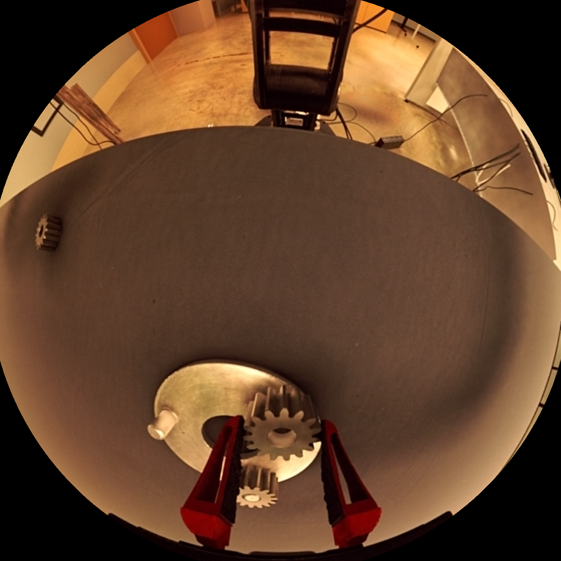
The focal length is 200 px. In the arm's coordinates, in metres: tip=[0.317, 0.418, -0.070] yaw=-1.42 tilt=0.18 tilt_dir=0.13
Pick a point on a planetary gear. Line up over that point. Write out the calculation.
Planetary gear: pixel (55, 241)
Where the gripper would land: (281, 400)
Offset right in the picture ≈ -0.265 m
Offset up in the picture ≈ 0.127 m
Picture right, in the arm's axes = (cos(yaw), sin(yaw)) = (cos(-1.42), sin(-1.42)) = (0.150, -0.989)
Picture up, in the arm's axes = (-sin(yaw), cos(yaw)) = (0.989, 0.150)
Move = offset right × picture right + offset up × picture up = -0.265 × (0.150, -0.989) + 0.127 × (0.989, 0.150) = (0.086, 0.281) m
Target = tip + move = (0.317, 0.418) + (0.086, 0.281) = (0.403, 0.699) m
Length of the move = √(0.086² + 0.281²) = 0.294 m
Lined up before the move (within 0.02 m)? 0.294 ≥ 0.02, so no
